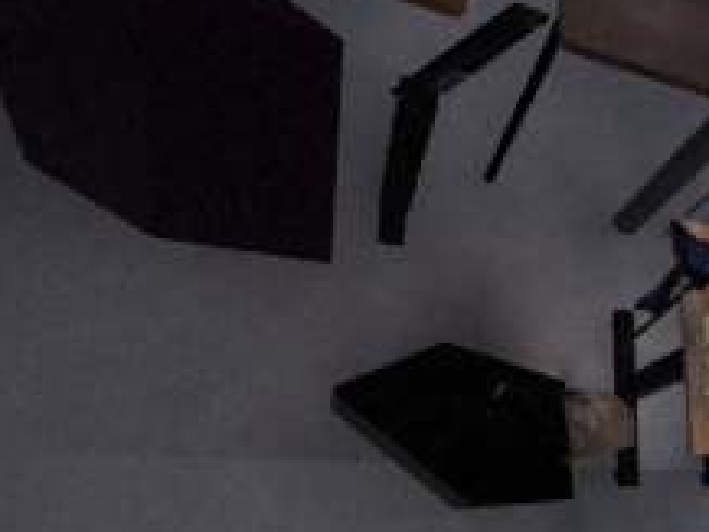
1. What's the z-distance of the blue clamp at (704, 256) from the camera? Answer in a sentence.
The camera is separated from the blue clamp at (704, 256) by 2.6 feet.
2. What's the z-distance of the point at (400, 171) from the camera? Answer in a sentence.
The camera is separated from the point at (400, 171) by 4.8 feet.
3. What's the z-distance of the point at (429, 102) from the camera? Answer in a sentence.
The camera is separated from the point at (429, 102) by 4.1 feet.
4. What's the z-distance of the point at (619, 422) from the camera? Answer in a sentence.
The camera is separated from the point at (619, 422) by 4.1 feet.
